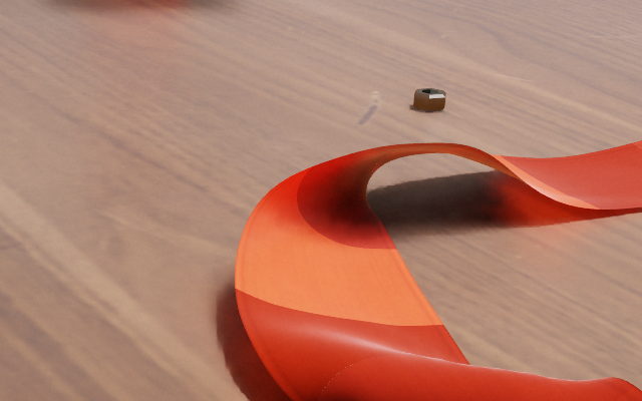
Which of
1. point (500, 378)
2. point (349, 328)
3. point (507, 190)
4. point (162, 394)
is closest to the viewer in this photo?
point (500, 378)

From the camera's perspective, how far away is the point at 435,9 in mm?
588

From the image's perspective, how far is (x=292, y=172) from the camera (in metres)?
0.385

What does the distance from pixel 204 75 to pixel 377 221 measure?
0.142 meters

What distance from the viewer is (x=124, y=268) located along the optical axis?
12.54 inches

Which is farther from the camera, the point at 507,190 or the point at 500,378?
the point at 507,190

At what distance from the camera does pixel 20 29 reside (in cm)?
53.0

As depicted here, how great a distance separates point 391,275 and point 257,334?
0.056 m

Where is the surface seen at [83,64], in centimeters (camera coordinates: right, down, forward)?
(-7.2, -4.1, 48.5)

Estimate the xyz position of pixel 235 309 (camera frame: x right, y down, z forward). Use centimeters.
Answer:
(-1.6, 2.0, 30.0)

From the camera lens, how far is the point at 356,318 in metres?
0.292

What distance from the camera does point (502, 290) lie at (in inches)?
12.36

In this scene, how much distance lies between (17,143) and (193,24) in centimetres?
15.7

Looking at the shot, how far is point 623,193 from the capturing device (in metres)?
0.375

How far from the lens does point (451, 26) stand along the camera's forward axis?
0.559 m

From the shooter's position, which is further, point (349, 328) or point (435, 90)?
point (435, 90)

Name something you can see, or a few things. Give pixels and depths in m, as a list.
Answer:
- hex nut (433, 95): 0.443 m
- red ribbon (337, 250): 0.326 m

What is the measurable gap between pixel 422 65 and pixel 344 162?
0.575 ft
